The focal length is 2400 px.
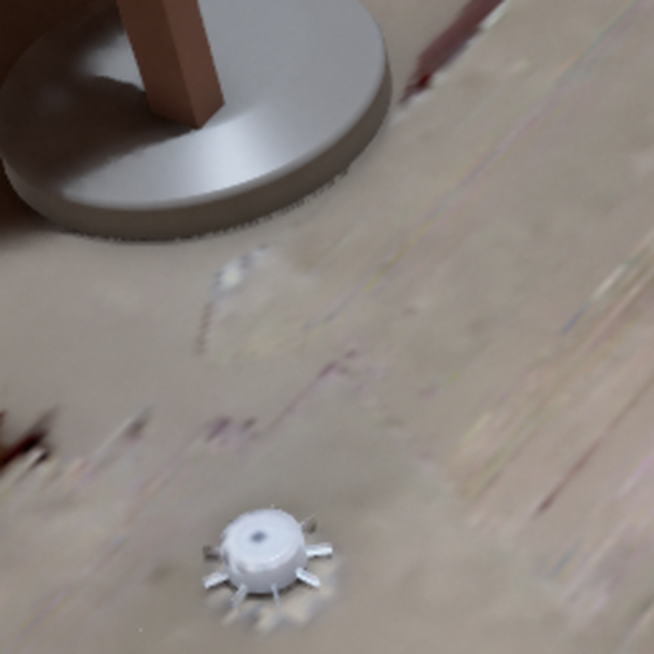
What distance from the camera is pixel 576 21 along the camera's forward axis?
132.6 cm

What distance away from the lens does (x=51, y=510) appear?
1109mm

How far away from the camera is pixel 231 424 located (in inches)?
44.55

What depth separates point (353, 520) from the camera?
1.072 m

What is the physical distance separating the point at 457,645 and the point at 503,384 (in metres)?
0.156

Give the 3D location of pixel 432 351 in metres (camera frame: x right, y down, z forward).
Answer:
(0.050, 0.011, 1.146)

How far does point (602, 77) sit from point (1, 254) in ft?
1.092

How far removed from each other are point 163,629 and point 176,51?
31.6 cm

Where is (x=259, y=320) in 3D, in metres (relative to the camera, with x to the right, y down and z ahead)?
(-0.033, -0.003, 1.184)

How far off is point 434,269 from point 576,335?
8.8 centimetres

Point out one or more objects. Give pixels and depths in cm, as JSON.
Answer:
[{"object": "white finned cylinder", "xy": [280, 548], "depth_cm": 104.3}, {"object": "flat grey disc", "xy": [325, 62], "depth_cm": 127.4}]

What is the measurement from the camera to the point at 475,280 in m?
1.179

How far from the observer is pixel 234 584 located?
41.46 inches

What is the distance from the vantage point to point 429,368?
3.732 ft

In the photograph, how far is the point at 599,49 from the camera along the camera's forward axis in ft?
4.275
